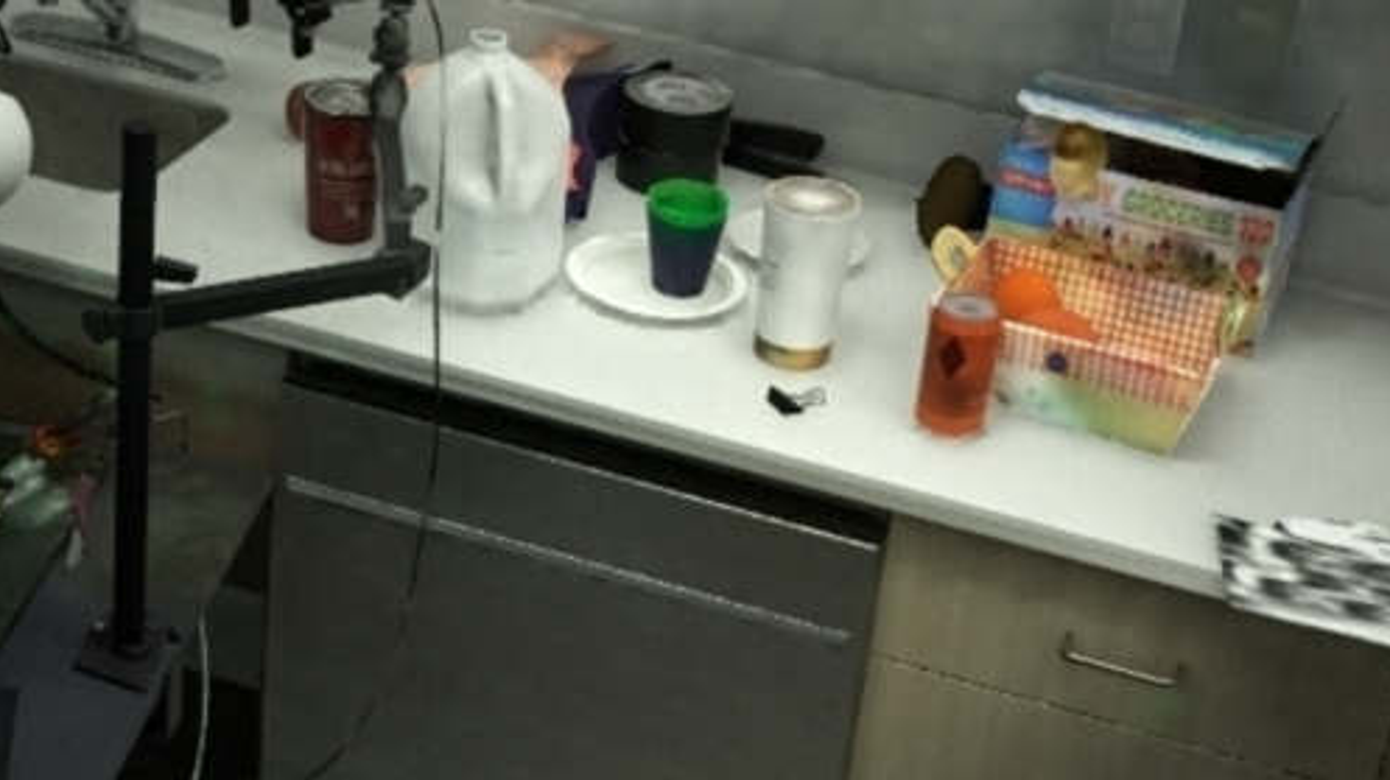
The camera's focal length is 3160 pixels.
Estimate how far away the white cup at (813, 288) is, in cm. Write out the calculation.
Actual size ≈ 8.0 cm
Opposite edges: (758, 283), (844, 291)
Apparent size = √((844 − 758)² + (291 − 283)²) = 86 px
Depth = focal length × actual size / apparent size = 3160 × 8.0 / 86 = 294.0 cm
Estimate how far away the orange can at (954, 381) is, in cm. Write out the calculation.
Actual size ≈ 13.0 cm
Opposite edges: (945, 436), (971, 293)
Apparent size = √((971 − 945)² + (436 − 293)²) = 145 px
Depth = focal length × actual size / apparent size = 3160 × 13.0 / 145 = 283.3 cm
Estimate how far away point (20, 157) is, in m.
2.59
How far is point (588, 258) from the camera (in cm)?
307.4
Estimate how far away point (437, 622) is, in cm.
301.7
